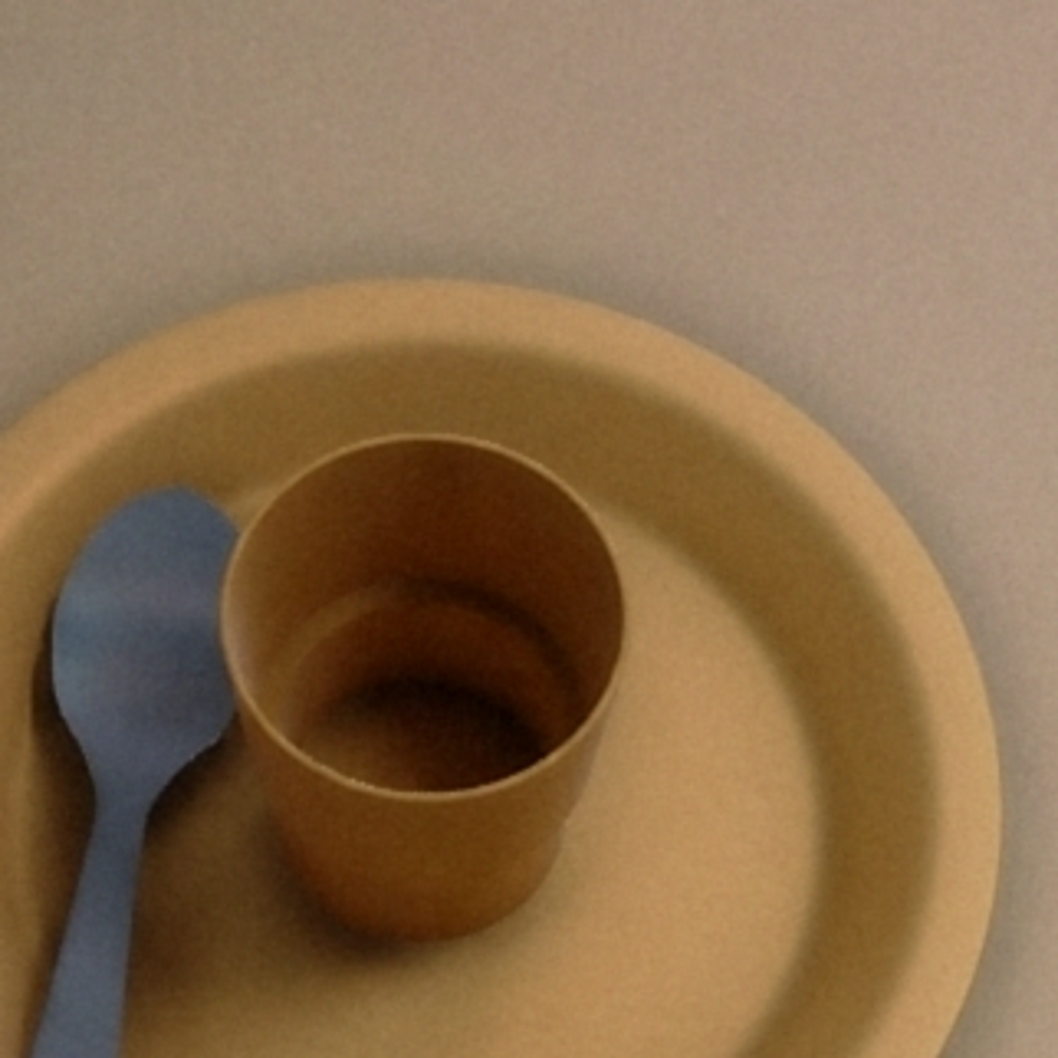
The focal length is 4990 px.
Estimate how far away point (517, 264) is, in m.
0.765
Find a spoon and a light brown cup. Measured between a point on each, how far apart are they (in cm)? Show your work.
Spoon: at (159, 635), depth ≈ 72.5 cm
Light brown cup: at (363, 599), depth ≈ 70.3 cm
Gap across the image ≈ 3.3 cm
Depth gap = 72.5 − 70.3 = 2.2 cm
Total distance = √(gap across the image² + depth gap²) = √(3.3² + 2.2²) = 4.0 cm
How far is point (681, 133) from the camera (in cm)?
77.8
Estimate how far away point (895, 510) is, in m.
0.739
